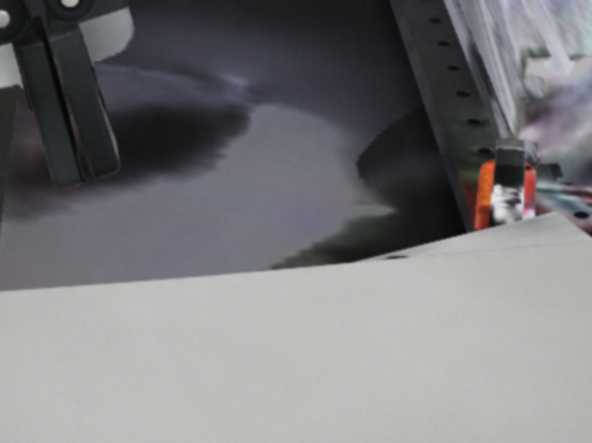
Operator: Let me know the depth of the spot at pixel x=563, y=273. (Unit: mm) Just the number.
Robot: 350
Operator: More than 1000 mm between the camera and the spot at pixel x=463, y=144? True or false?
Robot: False.
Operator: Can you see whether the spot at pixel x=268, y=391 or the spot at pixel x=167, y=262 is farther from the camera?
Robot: spot at pixel x=167, y=262
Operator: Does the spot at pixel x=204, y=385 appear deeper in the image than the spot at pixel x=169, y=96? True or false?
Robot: False.
